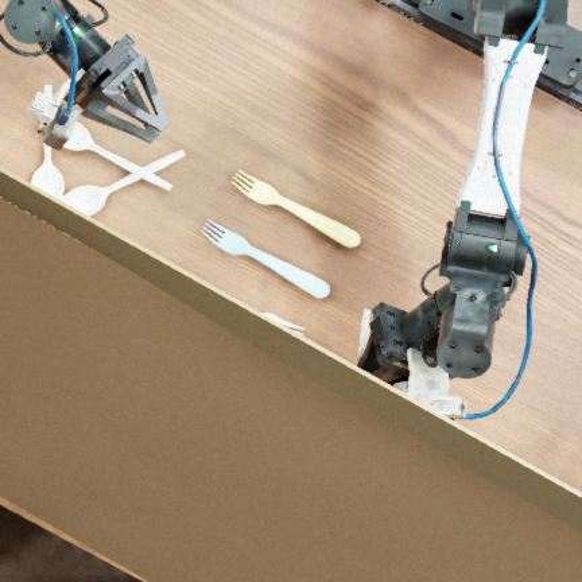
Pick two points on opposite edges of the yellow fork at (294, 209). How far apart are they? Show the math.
Physical size: about 15.6 cm
Opposite edges: (235, 180), (359, 242)
Size in the image = sqrt((359 - 235)^2 + (242 - 180)^2) = 139 px
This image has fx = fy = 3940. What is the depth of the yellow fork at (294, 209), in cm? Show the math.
Distance from the camera = focal length * physical size / size in the image = 3940 * 15.6 / 139 = 442.2 cm
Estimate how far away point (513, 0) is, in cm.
408.1
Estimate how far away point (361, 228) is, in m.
4.416
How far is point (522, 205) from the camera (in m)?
4.429
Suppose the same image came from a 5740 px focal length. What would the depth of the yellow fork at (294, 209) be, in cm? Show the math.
Distance from the camera = focal length * physical size / size in the image = 5740 * 15.6 / 139 = 644.2 cm
